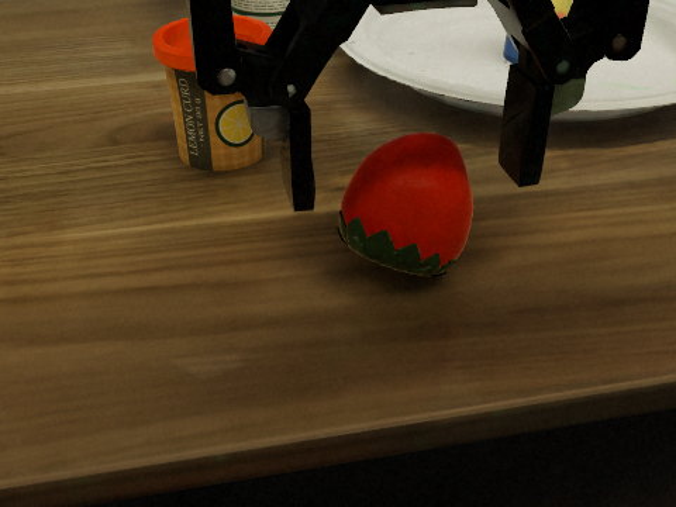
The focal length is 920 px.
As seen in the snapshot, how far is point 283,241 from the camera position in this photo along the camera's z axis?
0.350 metres

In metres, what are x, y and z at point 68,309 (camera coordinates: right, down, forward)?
(-0.093, 0.019, 0.314)

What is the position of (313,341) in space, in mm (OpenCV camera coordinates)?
(-8, 29, 299)

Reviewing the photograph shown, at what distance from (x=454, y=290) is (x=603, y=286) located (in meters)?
0.053

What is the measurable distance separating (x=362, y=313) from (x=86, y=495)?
0.353 feet

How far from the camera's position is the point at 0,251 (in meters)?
0.346

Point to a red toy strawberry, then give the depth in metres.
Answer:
(424, 230), 0.304 metres

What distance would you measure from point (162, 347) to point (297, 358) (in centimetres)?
4.5

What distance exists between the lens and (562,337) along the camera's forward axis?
0.983 feet

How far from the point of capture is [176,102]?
0.387m

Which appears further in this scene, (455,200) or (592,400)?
(455,200)

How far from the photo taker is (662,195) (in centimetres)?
37.9

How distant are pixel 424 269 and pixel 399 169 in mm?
35

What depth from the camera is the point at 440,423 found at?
0.269 metres

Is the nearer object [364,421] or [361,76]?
[364,421]

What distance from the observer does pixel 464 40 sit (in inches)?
20.79

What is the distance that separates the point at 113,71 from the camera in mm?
500

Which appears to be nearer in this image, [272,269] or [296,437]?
[296,437]
